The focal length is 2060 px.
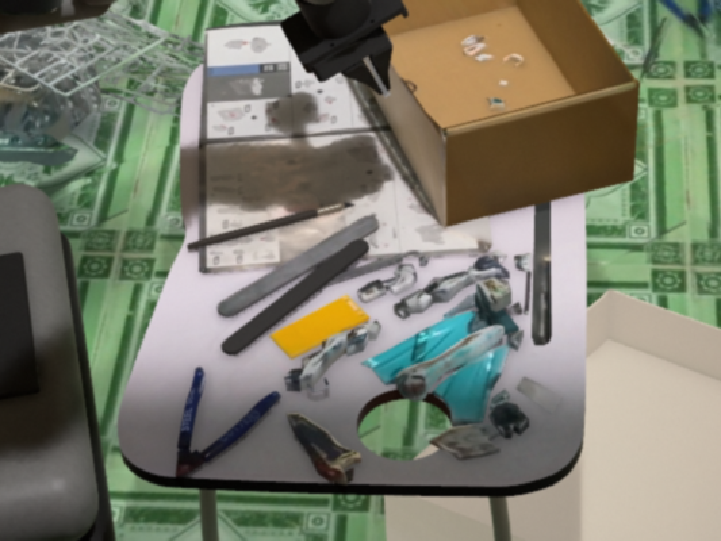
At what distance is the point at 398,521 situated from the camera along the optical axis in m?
1.992

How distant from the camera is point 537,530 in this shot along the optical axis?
2.007m

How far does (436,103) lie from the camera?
206.5 centimetres

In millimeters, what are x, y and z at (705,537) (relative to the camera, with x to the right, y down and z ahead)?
(332, 257, 1990)

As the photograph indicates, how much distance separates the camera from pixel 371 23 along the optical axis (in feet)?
5.809

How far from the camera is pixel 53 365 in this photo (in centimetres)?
200.7

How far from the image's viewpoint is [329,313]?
186.3 centimetres

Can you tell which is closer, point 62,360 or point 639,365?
point 62,360

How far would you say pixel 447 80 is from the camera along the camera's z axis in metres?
2.091

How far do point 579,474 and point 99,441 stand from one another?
18.94 inches

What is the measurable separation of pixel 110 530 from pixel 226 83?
47.4cm

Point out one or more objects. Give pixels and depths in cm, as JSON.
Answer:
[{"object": "black hobby knife", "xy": [240, 233], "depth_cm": 193.9}, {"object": "gray sanding stick", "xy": [360, 230], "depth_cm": 193.6}, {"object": "long black sanding stick", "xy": [244, 333], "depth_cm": 184.8}, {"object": "yellow card", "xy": [298, 337], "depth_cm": 184.3}]

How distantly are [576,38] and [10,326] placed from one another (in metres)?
0.624

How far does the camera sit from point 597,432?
2095mm

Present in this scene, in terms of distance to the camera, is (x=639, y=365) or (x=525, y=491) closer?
(x=525, y=491)

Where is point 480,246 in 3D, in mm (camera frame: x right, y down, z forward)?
(112, -22, 1917)

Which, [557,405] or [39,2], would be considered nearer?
[39,2]

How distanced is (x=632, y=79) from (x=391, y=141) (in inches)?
10.31
